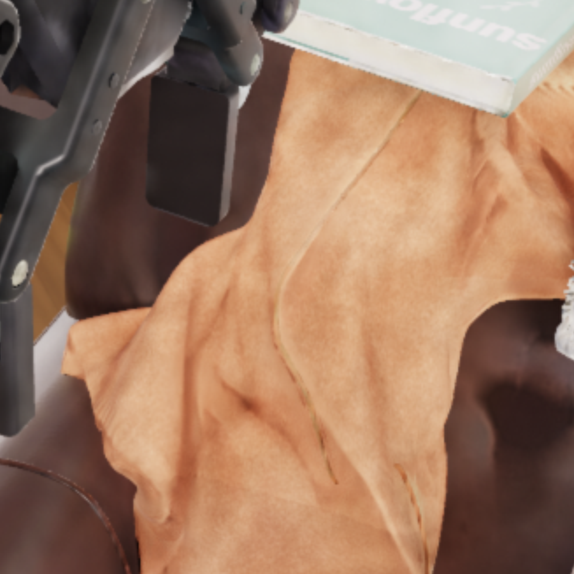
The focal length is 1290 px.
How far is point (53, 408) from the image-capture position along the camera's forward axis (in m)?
0.74

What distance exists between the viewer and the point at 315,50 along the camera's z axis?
68.2 cm

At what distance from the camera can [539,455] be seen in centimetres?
72.5

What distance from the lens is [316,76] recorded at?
735 mm

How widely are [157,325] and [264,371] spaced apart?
0.205ft

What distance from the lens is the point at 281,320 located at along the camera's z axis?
680mm

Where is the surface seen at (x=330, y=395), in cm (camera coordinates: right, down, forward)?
(2.2, 5.6, 66.5)

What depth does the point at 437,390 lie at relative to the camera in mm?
679

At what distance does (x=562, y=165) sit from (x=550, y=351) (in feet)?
0.35

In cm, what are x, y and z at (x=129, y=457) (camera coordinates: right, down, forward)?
(-8.2, 8.8, 66.3)

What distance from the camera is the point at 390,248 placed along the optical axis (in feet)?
2.24

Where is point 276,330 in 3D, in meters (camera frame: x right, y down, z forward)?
(-0.006, 0.023, 0.679)

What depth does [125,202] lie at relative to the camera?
79.8cm

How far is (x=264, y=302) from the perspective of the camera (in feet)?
2.27
